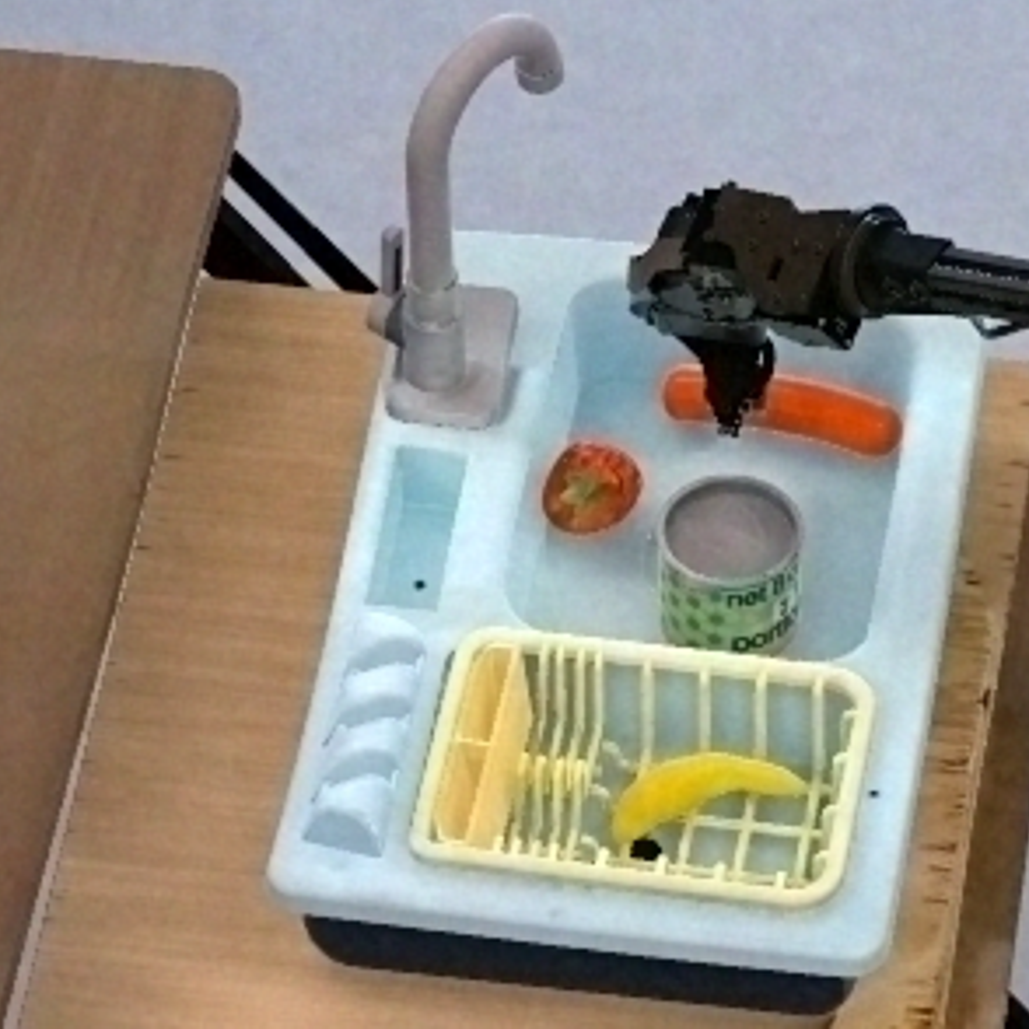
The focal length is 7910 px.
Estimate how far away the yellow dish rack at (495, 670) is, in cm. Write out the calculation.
Actual span: about 18.2 cm
Edges: (430, 742), (860, 795)
Span in the image = sqrt((860 - 430)^2 + (795 - 742)^2) = 433 px
Depth = focal length * actual span / span in the image = 7910 * 18.2 / 433 = 332.5 cm
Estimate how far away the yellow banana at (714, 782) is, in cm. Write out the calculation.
Actual span: about 6.9 cm
Edges: (616, 811), (773, 766)
Span in the image = sqrt((773 - 616)^2 + (811 - 766)^2) = 163 px
Depth = focal length * actual span / span in the image = 7910 * 6.9 / 163 = 334.8 cm
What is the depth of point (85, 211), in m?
3.52
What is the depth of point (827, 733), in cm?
338.0
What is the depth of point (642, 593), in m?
3.47
